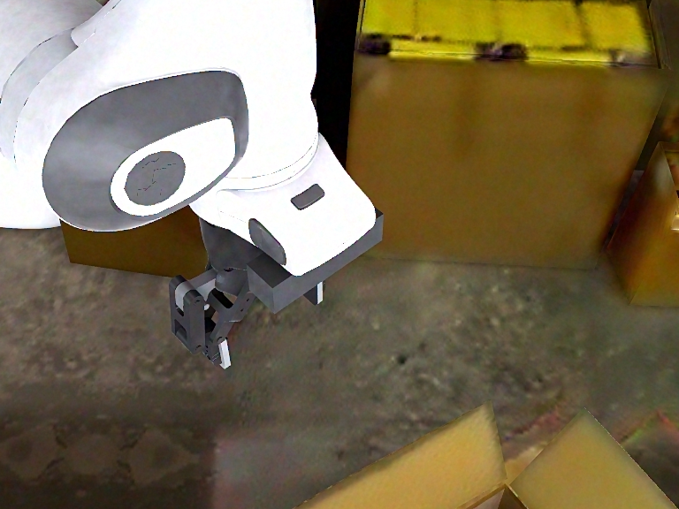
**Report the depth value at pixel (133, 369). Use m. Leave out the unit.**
1.50

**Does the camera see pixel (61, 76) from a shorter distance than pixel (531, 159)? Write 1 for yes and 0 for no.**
1

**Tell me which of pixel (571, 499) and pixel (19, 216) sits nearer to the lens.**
pixel (571, 499)

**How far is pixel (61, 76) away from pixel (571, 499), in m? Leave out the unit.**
0.85

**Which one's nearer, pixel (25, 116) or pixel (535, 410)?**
pixel (25, 116)

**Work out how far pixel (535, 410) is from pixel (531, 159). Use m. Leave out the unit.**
0.45

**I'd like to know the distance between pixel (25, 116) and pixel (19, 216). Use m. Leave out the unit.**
1.37

